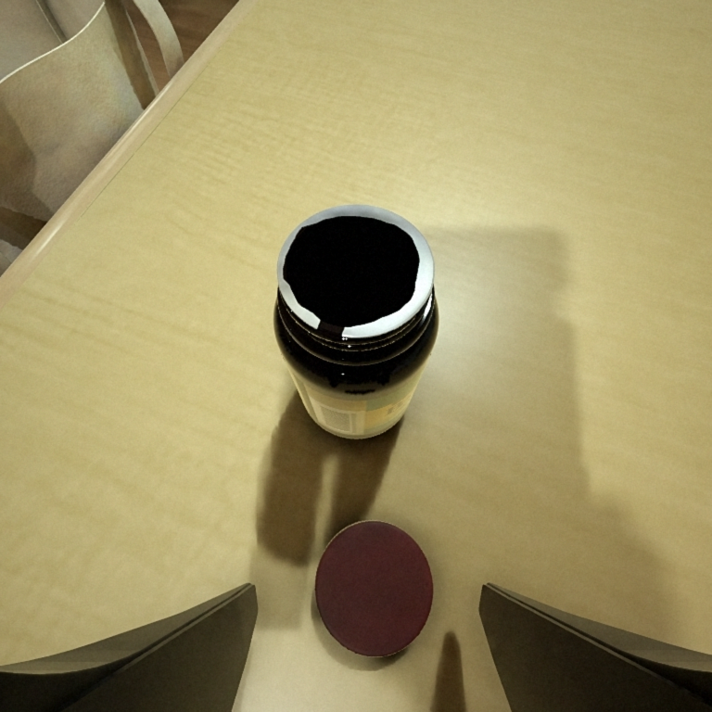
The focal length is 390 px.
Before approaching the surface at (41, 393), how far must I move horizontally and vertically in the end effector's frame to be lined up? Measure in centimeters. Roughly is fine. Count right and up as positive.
(-14, +3)

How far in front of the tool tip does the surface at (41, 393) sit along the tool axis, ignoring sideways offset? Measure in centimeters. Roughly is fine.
7

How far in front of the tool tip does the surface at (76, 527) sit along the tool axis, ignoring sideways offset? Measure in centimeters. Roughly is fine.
3

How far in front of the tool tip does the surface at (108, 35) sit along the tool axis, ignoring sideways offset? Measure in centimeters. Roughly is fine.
20

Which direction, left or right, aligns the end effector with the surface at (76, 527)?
left

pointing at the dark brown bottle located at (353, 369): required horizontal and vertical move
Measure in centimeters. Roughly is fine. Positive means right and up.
(+0, +7)

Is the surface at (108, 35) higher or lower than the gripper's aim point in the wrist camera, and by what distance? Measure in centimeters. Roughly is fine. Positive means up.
+20

